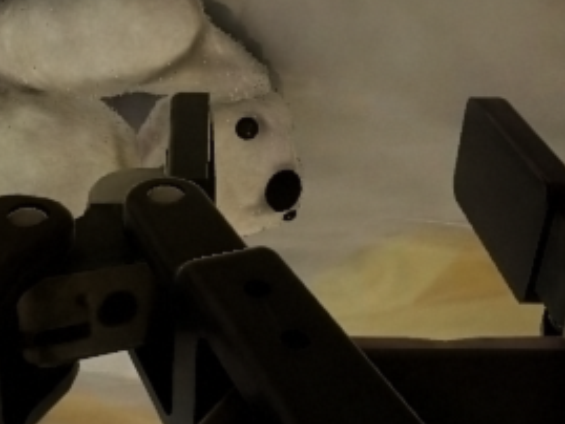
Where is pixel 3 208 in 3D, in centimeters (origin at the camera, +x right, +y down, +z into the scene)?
(-3.7, 0.0, 11.5)

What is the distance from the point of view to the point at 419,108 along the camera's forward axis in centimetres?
33.7

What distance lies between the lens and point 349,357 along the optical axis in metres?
0.089

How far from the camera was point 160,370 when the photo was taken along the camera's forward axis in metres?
0.125

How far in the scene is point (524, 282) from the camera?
14.7cm

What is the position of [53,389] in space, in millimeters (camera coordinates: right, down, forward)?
(-31, 24, 121)

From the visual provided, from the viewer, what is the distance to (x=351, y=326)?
0.525 metres

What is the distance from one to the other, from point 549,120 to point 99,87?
0.546 feet

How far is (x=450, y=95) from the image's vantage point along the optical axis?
0.326m

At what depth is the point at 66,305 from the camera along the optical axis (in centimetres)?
11.7

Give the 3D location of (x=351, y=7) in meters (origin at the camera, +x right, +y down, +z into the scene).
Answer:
(0.024, -0.071, 0.306)

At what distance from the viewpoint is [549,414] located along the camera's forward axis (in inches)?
3.72

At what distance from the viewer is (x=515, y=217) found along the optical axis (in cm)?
14.9
